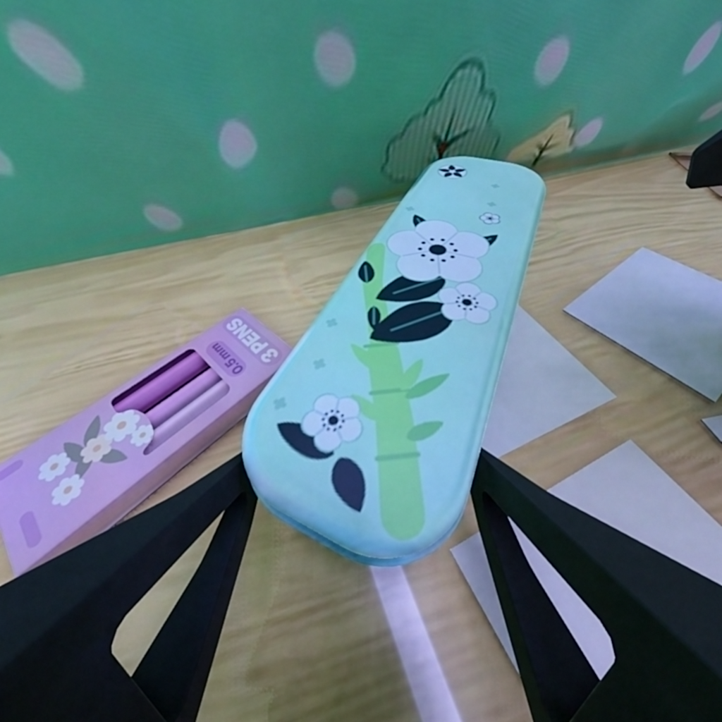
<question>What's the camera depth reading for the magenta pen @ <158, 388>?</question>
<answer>16.5 centimetres</answer>
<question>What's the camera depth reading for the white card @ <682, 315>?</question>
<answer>19.7 centimetres</answer>
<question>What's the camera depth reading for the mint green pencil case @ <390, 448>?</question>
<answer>8.5 centimetres</answer>
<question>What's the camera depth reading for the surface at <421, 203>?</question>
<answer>15.6 centimetres</answer>
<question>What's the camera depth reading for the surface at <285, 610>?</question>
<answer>12.0 centimetres</answer>
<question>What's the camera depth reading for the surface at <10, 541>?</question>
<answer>12.2 centimetres</answer>
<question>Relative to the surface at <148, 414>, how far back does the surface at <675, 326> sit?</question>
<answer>3.7 centimetres</answer>
